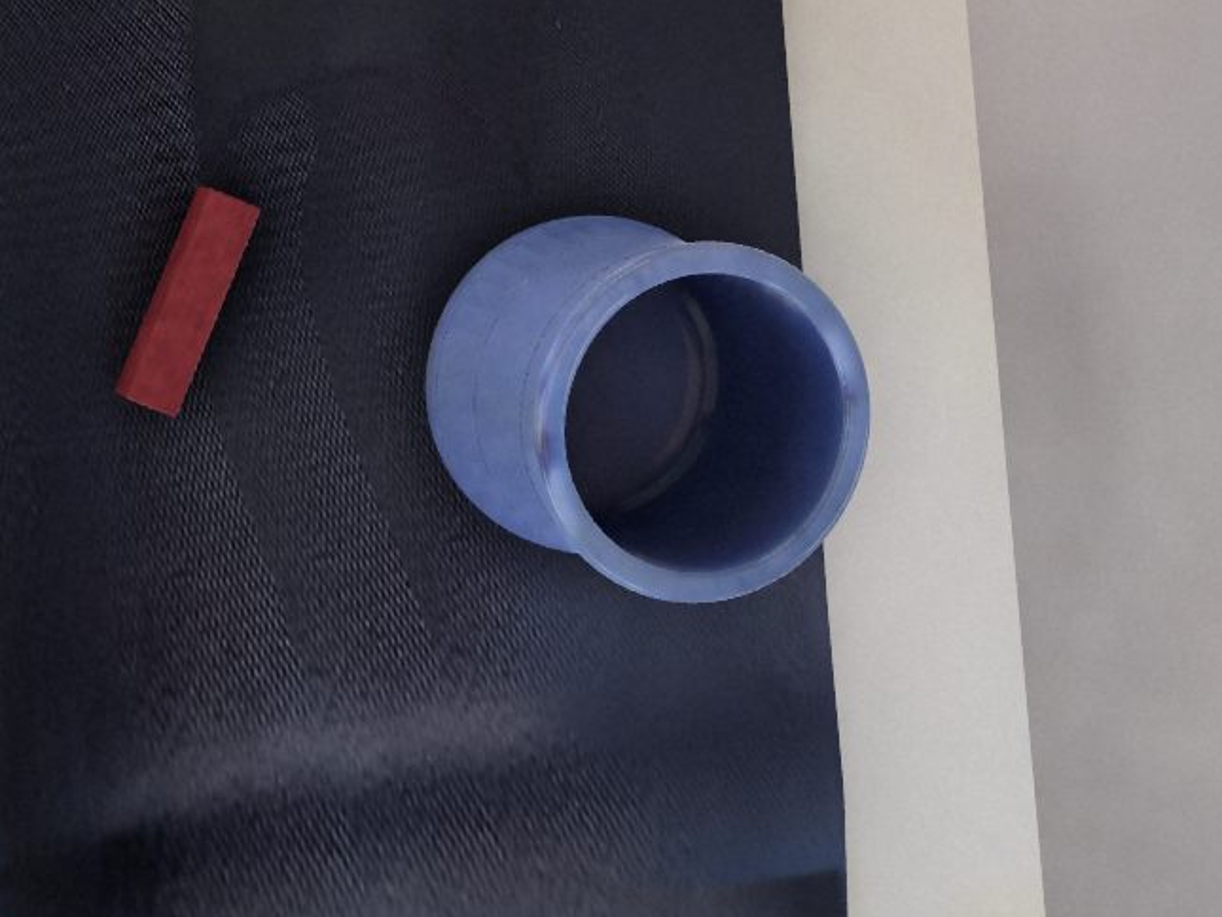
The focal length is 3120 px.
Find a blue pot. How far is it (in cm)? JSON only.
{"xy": [584, 334], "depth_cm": 57.1}
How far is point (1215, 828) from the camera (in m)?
0.628
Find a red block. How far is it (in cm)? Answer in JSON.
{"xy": [156, 341], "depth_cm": 60.6}
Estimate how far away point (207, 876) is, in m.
0.631
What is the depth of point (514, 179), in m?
0.643
